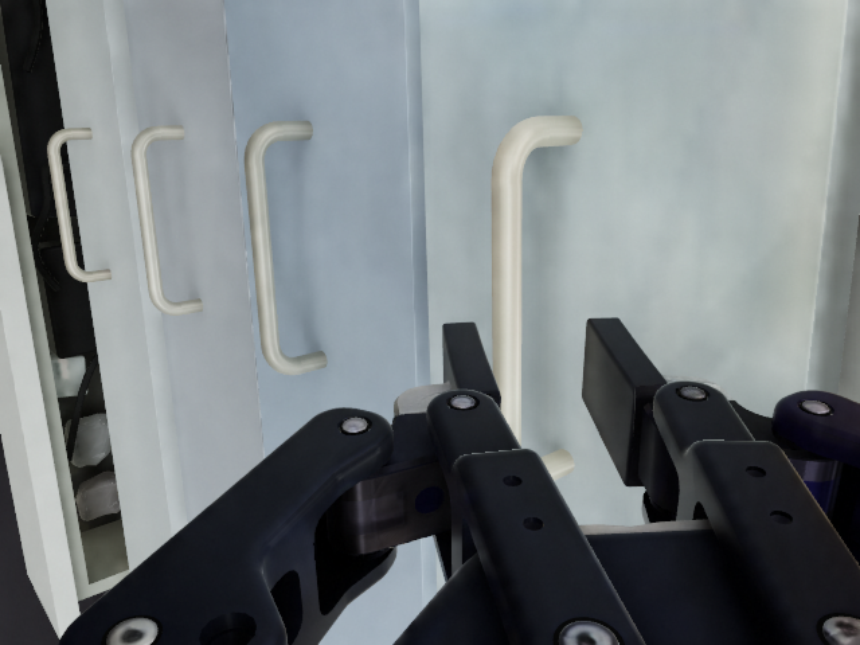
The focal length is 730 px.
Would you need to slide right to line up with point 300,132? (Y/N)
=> N.
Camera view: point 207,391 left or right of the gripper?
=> Left.
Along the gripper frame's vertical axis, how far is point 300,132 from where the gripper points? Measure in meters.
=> Up: 0.030m.
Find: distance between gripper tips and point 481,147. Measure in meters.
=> ~0.090m.
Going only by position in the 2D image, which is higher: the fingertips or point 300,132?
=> Point 300,132.
